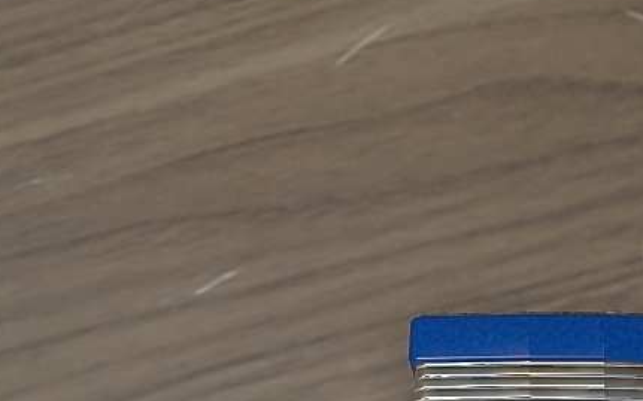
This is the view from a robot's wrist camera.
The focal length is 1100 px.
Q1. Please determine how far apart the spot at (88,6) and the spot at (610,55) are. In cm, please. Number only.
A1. 11.4

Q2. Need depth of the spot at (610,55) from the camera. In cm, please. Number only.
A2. 22.7

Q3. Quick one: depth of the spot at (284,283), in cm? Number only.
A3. 21.6

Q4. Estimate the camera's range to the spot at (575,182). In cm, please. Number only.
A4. 21.6

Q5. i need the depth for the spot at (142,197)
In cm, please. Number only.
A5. 22.9

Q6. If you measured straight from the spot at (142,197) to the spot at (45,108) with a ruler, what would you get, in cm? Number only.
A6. 3.1

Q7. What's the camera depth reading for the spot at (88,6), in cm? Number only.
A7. 25.2

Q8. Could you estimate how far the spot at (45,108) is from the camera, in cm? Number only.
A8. 24.2

